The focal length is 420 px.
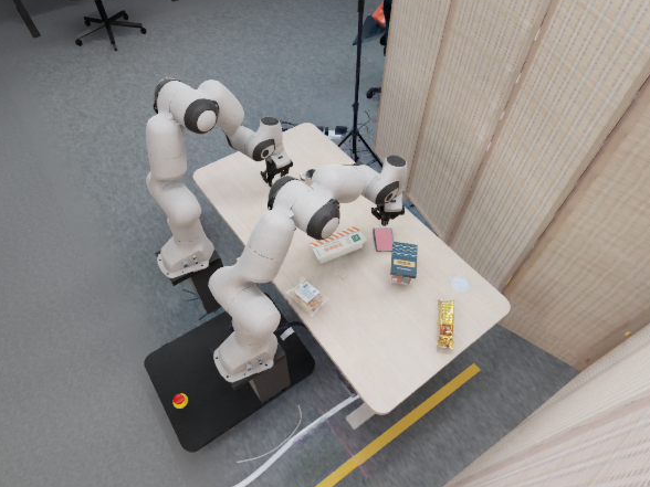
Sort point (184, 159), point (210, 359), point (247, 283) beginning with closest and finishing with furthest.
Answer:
point (247, 283), point (184, 159), point (210, 359)

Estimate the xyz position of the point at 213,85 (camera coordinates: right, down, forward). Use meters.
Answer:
(-0.341, -0.485, 1.293)

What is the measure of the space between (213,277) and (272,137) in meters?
0.664

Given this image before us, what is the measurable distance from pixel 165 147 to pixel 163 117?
85 mm

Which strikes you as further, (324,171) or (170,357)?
(170,357)

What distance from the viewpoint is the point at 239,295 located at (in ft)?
3.819

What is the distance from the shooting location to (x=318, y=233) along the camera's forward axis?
1.084 m

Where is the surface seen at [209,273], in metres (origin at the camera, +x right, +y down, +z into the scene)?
(-0.484, 0.125, 1.755)

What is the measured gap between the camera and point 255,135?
159.5cm

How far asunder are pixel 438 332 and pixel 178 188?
1.043 metres

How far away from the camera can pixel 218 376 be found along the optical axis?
6.572ft

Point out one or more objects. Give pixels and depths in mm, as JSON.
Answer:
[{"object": "dark box", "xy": [405, 265], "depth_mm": 1561}, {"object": "gold biscuit package", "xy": [443, 336], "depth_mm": 1477}]

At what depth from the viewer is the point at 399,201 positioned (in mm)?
1504

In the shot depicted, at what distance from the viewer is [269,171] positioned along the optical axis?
179.0cm

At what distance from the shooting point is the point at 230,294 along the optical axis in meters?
1.169

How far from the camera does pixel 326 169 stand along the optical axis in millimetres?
1132

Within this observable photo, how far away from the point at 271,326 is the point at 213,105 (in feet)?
2.188

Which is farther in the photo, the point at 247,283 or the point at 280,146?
the point at 280,146
